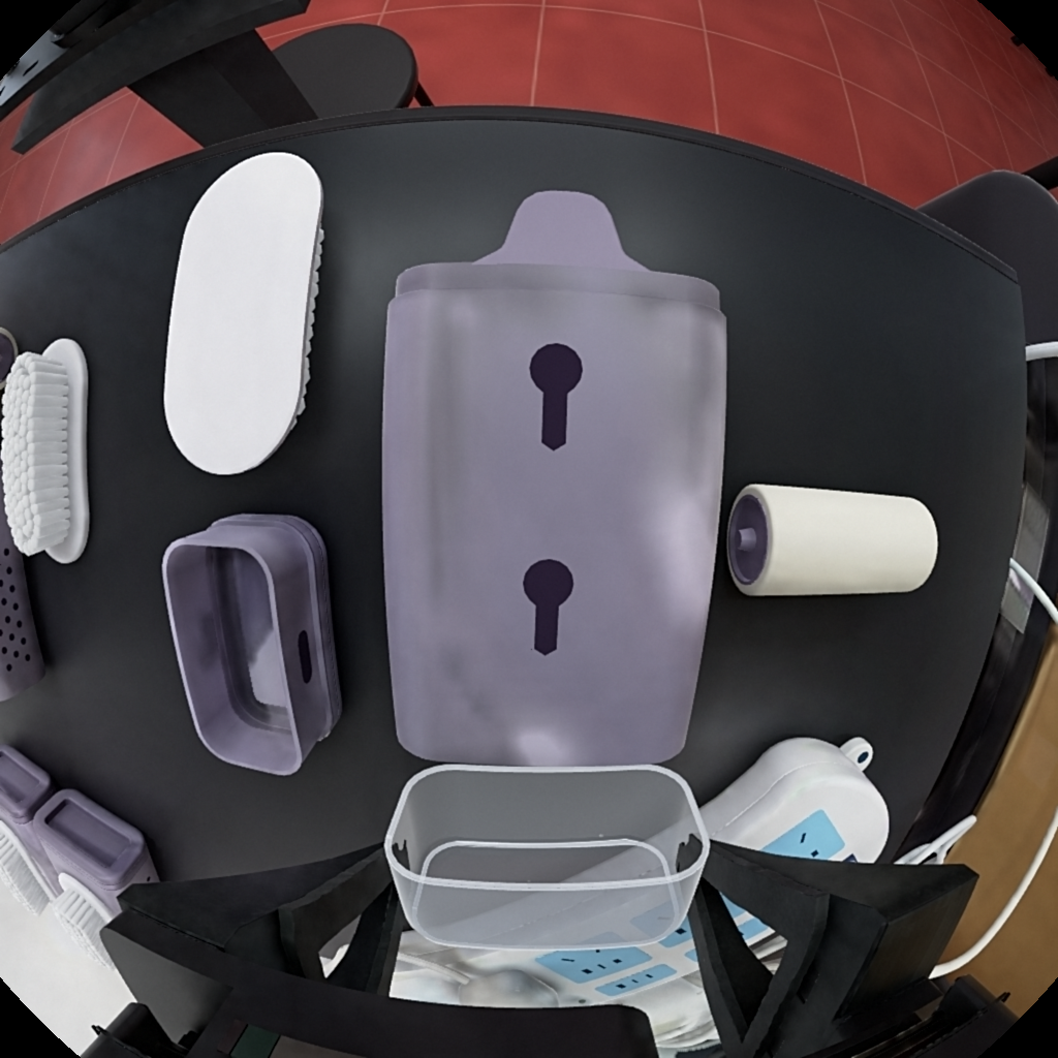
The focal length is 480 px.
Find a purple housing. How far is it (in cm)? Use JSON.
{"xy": [485, 493], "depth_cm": 8.9}
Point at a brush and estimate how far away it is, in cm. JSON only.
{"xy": [36, 463], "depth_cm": 10.7}
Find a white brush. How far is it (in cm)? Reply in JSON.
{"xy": [229, 368], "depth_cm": 10.3}
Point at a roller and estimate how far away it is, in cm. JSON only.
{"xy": [900, 536], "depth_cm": 10.4}
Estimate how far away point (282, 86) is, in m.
0.20
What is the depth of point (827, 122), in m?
0.69
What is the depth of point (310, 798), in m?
0.15
